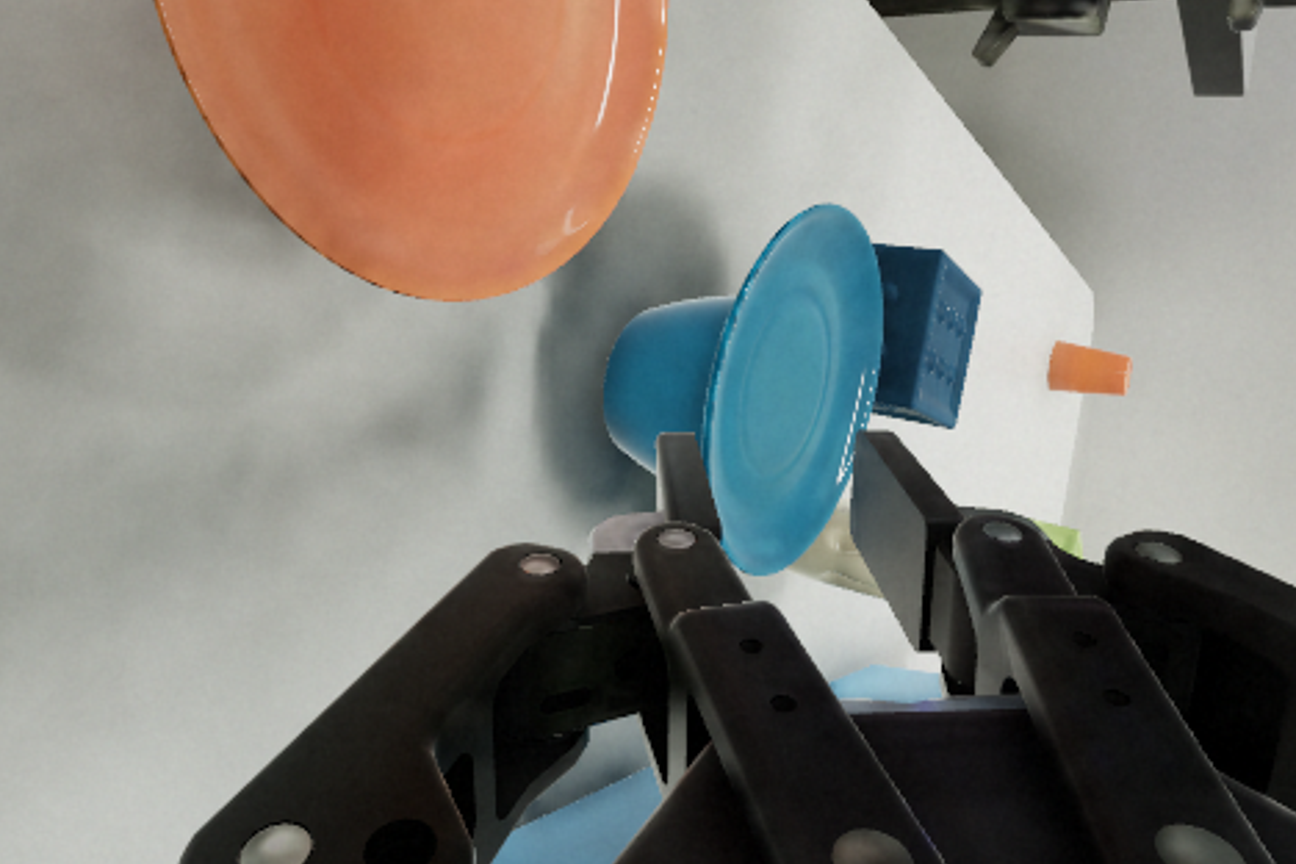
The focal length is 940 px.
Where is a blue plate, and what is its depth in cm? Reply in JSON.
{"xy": [779, 411], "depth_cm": 24.8}
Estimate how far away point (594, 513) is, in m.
0.262
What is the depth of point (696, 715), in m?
0.099
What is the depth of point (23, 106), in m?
0.135
